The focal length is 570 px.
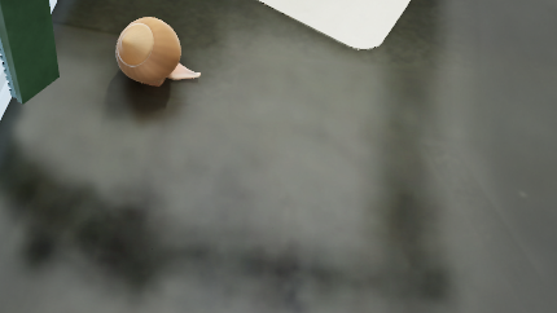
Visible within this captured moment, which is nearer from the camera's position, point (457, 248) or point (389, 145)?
point (457, 248)

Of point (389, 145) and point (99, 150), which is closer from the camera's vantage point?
point (99, 150)

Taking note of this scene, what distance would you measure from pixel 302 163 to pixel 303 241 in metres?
0.05

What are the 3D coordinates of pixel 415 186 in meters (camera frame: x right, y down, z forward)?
(0.076, 0.018, 0.329)

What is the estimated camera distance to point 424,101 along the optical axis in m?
0.36

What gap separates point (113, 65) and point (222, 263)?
5.66 inches

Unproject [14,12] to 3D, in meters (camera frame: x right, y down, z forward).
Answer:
(-0.104, -0.057, 0.222)

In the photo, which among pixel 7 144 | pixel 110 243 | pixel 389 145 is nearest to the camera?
pixel 110 243

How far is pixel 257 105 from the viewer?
34.5 cm

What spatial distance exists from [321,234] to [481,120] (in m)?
0.13

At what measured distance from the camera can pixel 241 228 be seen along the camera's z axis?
11.84 inches

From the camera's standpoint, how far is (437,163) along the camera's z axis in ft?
1.11

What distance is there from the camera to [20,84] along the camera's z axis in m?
0.25

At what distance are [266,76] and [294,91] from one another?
0.02m

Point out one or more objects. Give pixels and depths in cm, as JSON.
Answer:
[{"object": "small orange brown onion", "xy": [150, 44], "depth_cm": 31.2}]

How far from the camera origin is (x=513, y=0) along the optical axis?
1.383 ft

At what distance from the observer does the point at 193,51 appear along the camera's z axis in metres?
0.36

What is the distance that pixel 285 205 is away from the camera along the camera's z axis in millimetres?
312
